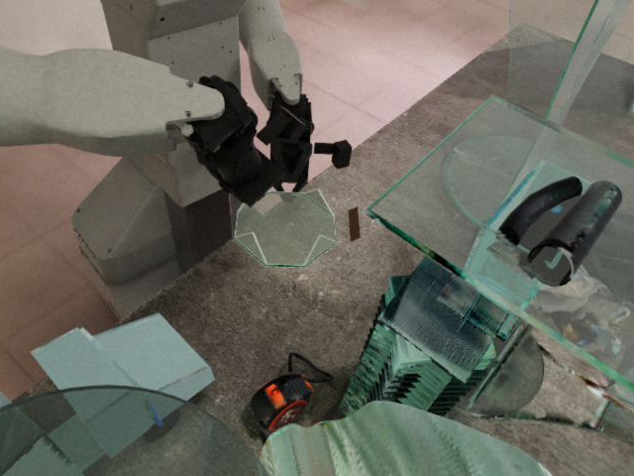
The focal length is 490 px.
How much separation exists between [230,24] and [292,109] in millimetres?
186

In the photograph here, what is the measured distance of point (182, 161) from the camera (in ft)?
3.29

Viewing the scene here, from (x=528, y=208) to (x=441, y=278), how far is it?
10.7cm

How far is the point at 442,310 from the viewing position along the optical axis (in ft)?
1.51

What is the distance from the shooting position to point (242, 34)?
0.97 m

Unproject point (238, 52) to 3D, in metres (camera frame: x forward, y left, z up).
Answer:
(0.929, 0.149, 0.351)

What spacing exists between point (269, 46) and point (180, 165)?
29.6 centimetres

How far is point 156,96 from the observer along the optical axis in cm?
49.2

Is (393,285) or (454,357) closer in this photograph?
(454,357)

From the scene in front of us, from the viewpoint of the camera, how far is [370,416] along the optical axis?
0.33 metres

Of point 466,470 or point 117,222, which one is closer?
point 466,470

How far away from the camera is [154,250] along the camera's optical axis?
4.459ft

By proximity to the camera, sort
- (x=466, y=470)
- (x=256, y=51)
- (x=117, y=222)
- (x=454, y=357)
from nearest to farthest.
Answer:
(x=466, y=470), (x=454, y=357), (x=256, y=51), (x=117, y=222)

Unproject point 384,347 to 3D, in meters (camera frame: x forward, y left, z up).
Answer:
(0.482, -0.067, -0.108)

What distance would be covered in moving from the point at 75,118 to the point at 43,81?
0.05m

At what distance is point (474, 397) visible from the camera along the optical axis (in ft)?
2.15

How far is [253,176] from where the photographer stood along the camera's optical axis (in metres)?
0.64
